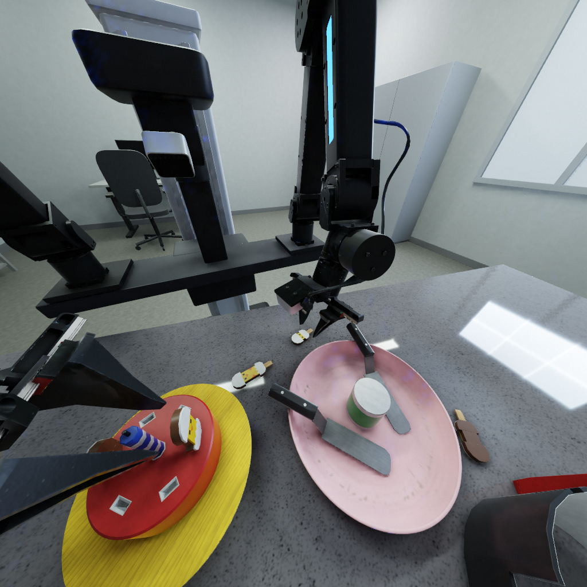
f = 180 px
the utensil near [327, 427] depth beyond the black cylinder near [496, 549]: 0.102 metres
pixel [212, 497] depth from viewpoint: 0.178 metres
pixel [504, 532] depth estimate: 0.156 metres
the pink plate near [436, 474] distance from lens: 0.220 metres
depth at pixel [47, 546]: 0.185 metres
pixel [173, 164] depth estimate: 0.211 metres
